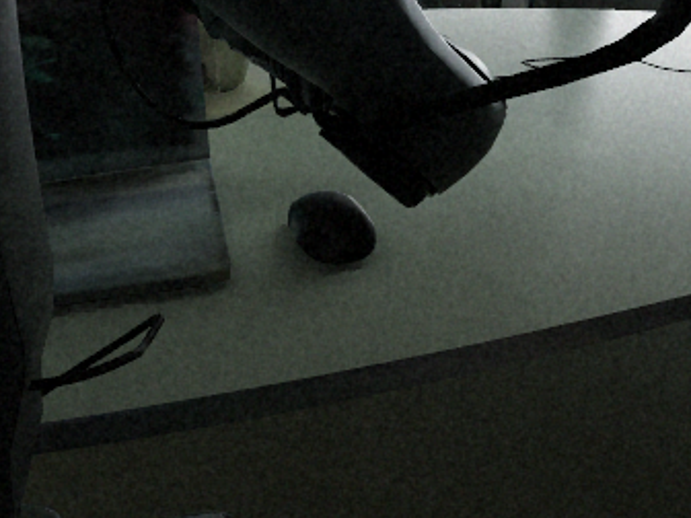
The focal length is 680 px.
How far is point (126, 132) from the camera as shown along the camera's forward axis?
660 mm

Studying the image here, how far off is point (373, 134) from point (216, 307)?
27.0cm

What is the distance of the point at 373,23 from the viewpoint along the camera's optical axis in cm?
23.9

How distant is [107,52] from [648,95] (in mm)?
802

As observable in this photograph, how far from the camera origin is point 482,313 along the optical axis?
0.485 m

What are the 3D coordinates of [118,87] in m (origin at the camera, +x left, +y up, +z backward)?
(0.220, 0.169, -0.628)

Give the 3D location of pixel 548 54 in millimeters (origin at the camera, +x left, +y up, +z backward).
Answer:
(-377, 379, -1192)

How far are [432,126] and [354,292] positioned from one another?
0.835ft

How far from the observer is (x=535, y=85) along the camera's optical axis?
0.648 ft

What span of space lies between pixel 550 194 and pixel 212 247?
0.338 m

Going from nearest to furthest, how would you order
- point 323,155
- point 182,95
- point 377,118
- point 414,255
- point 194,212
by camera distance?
1. point 377,118
2. point 414,255
3. point 194,212
4. point 182,95
5. point 323,155

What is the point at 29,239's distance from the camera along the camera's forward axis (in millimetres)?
227

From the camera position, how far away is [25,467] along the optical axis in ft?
0.798

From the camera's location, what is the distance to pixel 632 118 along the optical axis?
0.881m

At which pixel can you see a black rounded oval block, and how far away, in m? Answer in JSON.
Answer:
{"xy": [344, 235], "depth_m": 0.535}

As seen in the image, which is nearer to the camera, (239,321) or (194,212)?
(239,321)

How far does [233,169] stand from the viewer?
0.718 m

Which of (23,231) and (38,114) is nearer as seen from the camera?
(23,231)
